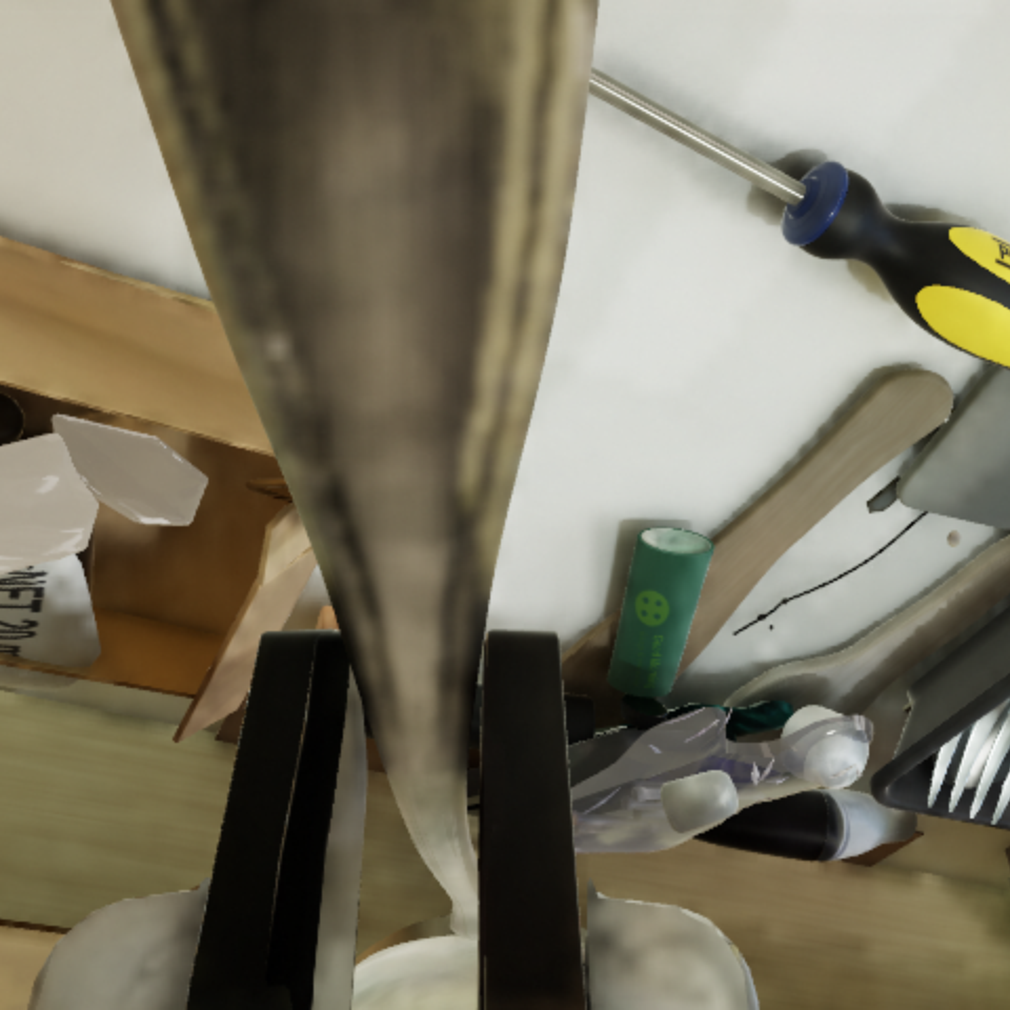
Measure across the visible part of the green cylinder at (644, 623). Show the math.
Physical size ≈ 2.6 cm
Edges: (621, 617), (687, 636)
Size in the image = sqrt((687 - 621)^2 + (636 - 617)^2) = 69 px
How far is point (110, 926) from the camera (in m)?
0.085
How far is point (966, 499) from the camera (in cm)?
38.5
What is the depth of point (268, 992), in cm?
7.8
